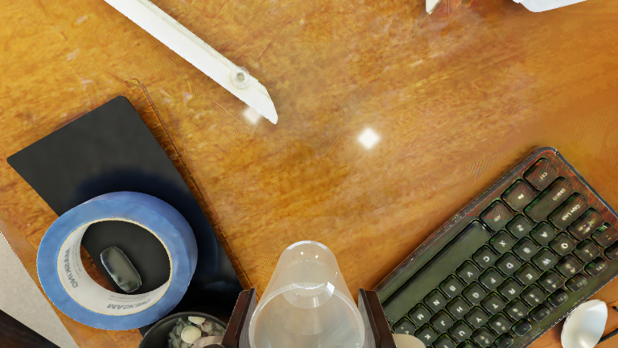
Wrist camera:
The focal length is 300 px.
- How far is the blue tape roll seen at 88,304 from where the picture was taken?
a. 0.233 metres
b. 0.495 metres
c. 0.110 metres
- a. 0.233 metres
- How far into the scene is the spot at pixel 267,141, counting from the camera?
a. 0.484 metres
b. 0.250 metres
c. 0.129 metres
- b. 0.250 metres
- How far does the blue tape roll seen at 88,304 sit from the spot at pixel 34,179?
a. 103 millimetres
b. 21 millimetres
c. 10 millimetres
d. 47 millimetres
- a. 103 millimetres
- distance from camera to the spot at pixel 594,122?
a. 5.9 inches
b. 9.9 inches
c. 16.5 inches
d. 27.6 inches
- b. 9.9 inches
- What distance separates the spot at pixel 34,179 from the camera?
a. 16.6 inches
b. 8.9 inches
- b. 8.9 inches
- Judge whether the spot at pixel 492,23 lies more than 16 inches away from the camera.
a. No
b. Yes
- a. No
